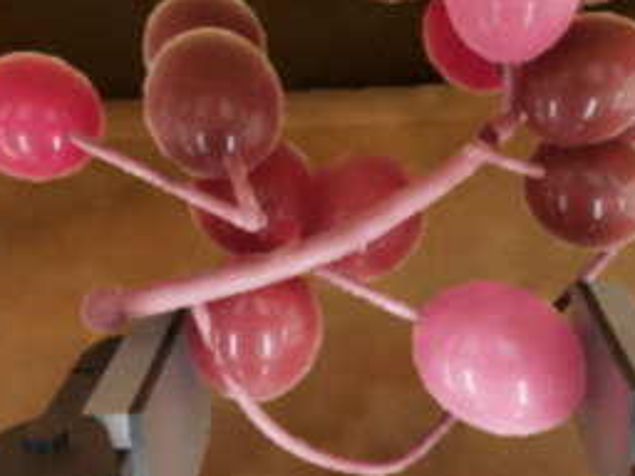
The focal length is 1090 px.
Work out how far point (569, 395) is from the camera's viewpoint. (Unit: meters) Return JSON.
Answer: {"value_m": 0.140}
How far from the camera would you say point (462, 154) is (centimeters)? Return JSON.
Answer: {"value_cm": 14.3}
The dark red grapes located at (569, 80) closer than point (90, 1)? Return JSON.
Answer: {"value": true}
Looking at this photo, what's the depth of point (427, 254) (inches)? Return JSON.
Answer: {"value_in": 9.6}
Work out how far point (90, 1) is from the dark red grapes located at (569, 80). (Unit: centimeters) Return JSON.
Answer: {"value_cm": 23.6}
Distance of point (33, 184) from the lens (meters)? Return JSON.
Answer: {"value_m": 0.282}
